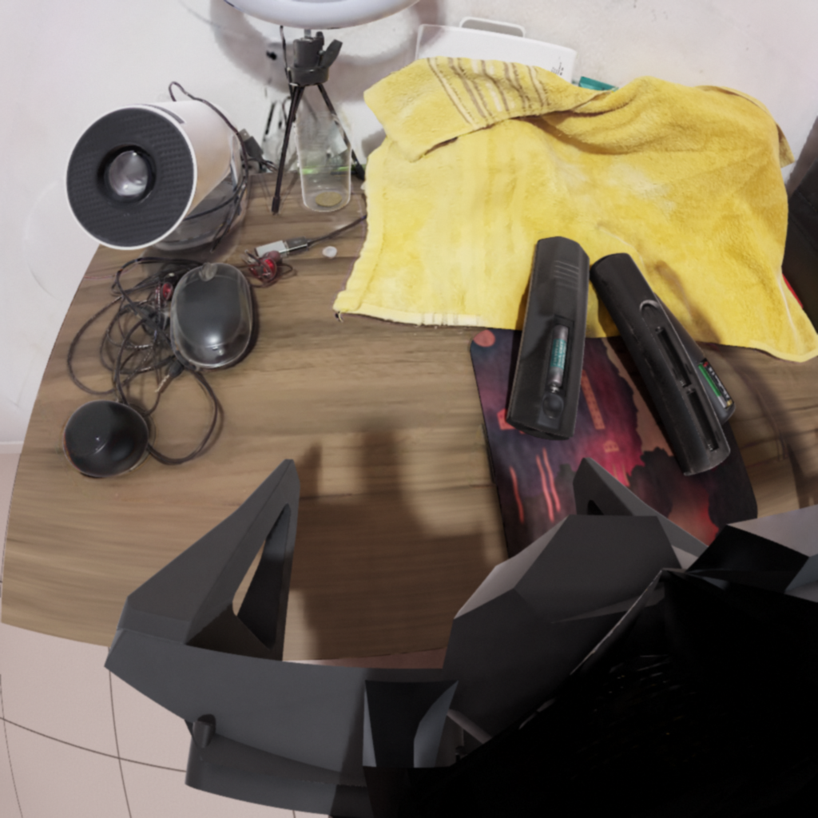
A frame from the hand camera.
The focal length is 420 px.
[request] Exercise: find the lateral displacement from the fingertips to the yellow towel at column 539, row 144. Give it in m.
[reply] 0.109 m right
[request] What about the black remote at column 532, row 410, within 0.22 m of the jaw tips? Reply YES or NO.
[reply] YES
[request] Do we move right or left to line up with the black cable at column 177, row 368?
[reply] left
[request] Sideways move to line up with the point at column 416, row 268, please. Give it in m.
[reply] 0.005 m left
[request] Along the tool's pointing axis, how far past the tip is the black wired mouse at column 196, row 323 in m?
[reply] 0.140 m
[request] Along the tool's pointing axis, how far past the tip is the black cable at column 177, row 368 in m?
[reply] 0.126 m
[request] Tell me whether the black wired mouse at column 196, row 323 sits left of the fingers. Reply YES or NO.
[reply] YES
